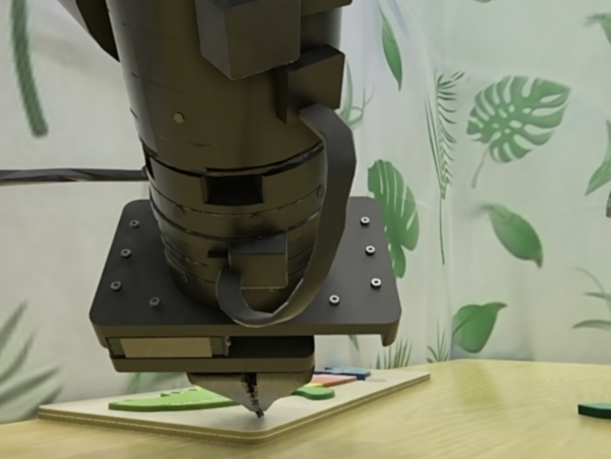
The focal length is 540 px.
Operator: Guess how far the wooden crocodile puzzle board at column 187, row 422 is from the lens. Report lengths in centimeters. Roughly is fine. Leave out the unit.
Robot: 23
Operator: depth of the point at column 193, row 119
Report lengths in centimeters. Roughly is fine. Leave out the unit.
Robot: 12
Operator: which one closer to camera, the point at column 148, row 337 or the point at column 320, row 52?
Robot: point at column 320, row 52
Operator: Which object lies further away from the lens, the point at column 243, row 112 or the point at column 425, row 410?
Robot: point at column 425, row 410
Operator: Is the point at column 164, row 133 less than 9 centimeters away from where the picture was taken? Yes or no?
Robot: No.
